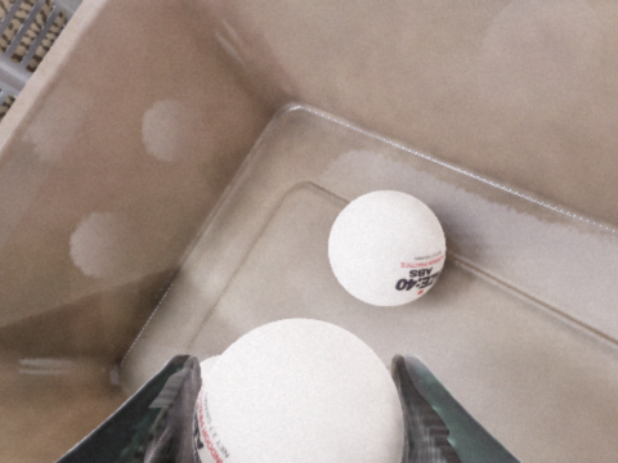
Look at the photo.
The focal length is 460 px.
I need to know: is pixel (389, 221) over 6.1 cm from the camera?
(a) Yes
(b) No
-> a
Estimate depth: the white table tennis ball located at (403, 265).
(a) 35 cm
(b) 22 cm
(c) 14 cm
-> c
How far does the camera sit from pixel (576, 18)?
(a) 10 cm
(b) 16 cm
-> a
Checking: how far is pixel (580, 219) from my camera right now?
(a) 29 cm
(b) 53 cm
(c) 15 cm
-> c
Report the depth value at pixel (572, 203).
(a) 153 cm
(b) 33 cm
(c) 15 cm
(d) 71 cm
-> c
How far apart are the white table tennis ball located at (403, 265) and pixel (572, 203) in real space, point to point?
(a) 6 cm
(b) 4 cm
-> a
